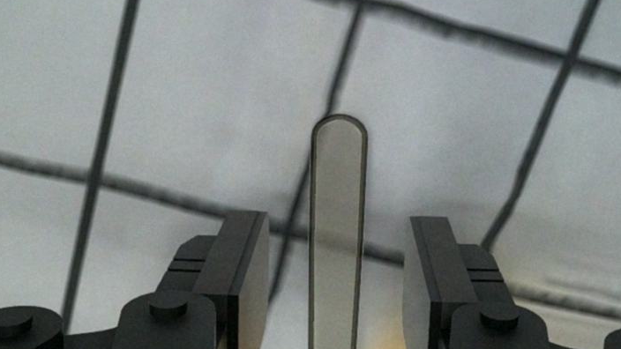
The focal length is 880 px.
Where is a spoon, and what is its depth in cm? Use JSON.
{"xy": [327, 325], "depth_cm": 17.4}
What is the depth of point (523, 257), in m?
0.171
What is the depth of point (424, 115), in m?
0.160
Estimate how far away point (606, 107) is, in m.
0.158
